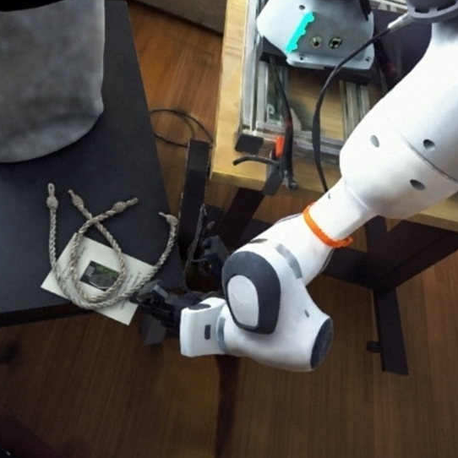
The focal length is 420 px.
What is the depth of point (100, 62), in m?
0.86
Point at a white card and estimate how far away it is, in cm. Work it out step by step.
Position in the image: (95, 258)
Opposite edges: (85, 291), (104, 245)
Span in the image = sqrt((104 - 85)^2 + (291 - 245)^2) = 50 px
Actual span: about 10.0 cm
Depth = focal length * actual span / span in the image = 420 * 10.0 / 50 = 84.0 cm
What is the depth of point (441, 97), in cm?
33.0
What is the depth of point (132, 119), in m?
1.02
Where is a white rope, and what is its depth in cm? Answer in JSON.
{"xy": [66, 292], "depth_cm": 77.0}
